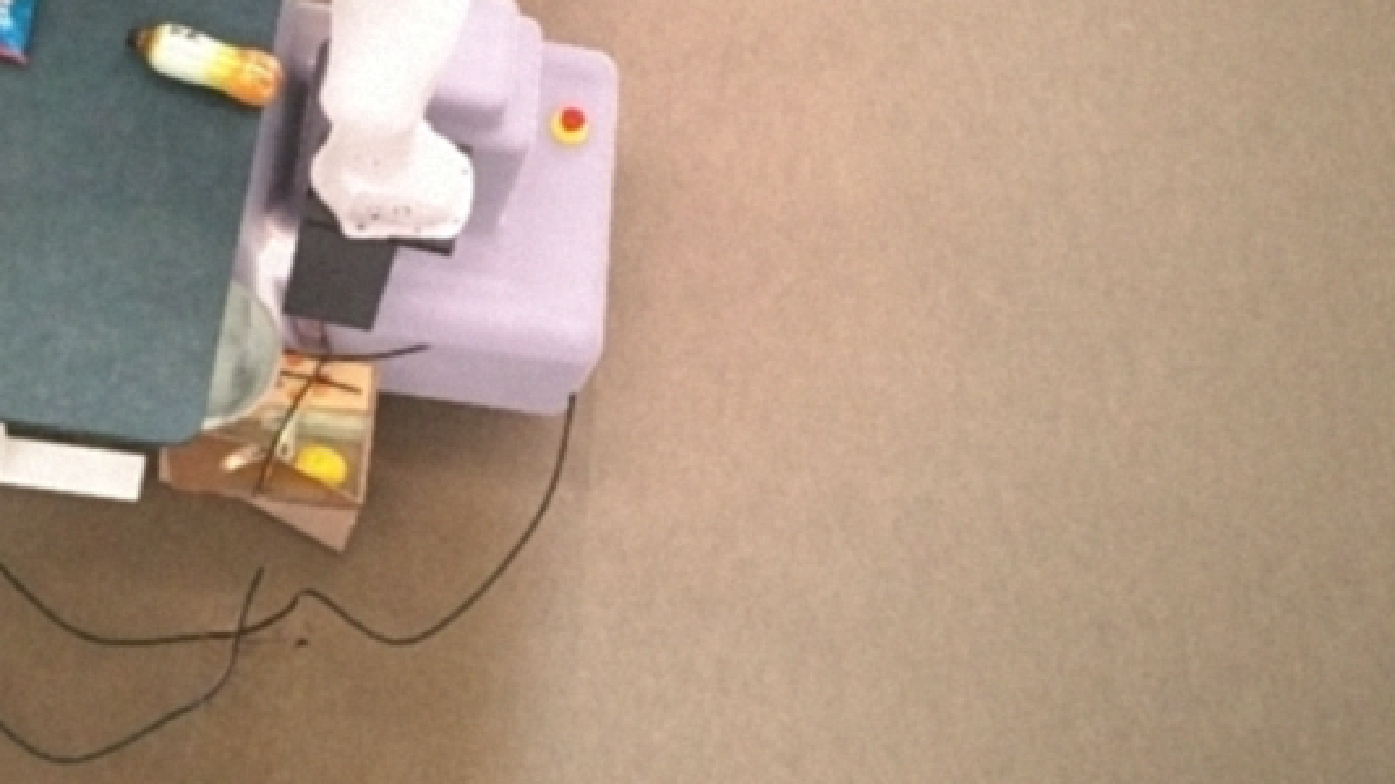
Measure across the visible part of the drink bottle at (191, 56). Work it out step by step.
Actual span ≈ 19.9 cm
Edges: (140, 39), (276, 84)
Span in pixels = √((276 − 140)² + (84 − 39)²) = 143 px
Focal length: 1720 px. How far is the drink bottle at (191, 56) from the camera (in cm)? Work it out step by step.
Distance from the camera = focal length × actual span / span in pixels = 1720 × 19.9 / 143 = 239.4 cm
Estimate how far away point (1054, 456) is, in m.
3.261
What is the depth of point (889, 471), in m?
3.166
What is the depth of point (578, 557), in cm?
295.1
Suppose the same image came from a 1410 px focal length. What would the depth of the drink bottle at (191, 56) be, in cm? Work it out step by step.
Distance from the camera = focal length × actual span / span in pixels = 1410 × 19.9 / 143 = 196.2 cm
